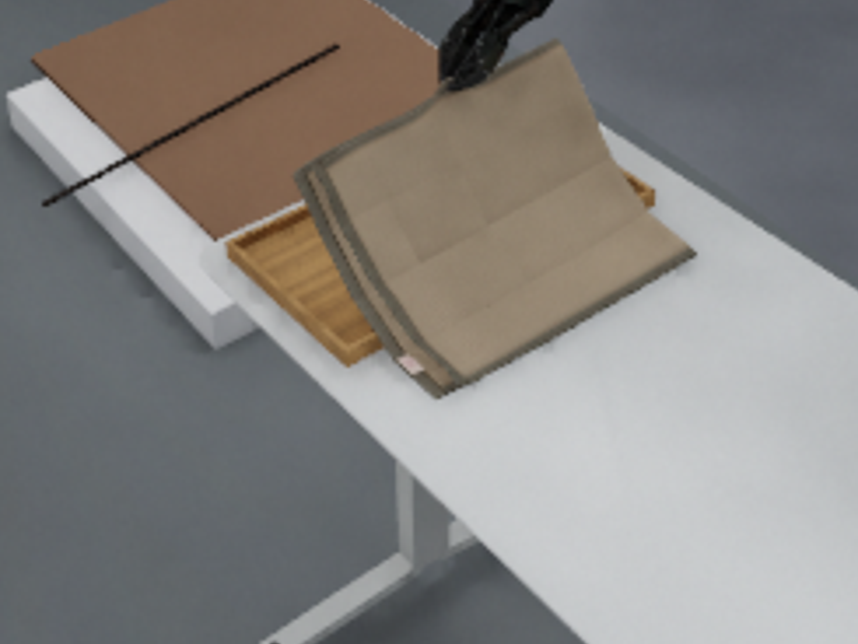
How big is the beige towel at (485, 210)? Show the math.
Actual size ≈ 32.5 cm
Edge pixels: (420, 101), (559, 335)
Size in the image = √((559 - 420)² + (335 - 101)²) = 272 px
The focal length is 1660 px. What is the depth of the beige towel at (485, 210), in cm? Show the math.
Depth = focal length · actual size / size in the image = 1660 · 32.5 / 272 = 198.3 cm
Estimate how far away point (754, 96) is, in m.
3.645
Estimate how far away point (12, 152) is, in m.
3.688
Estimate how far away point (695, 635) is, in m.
1.605
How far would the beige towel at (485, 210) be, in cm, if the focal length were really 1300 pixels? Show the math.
Depth = focal length · actual size / size in the image = 1300 · 32.5 / 272 = 155.3 cm
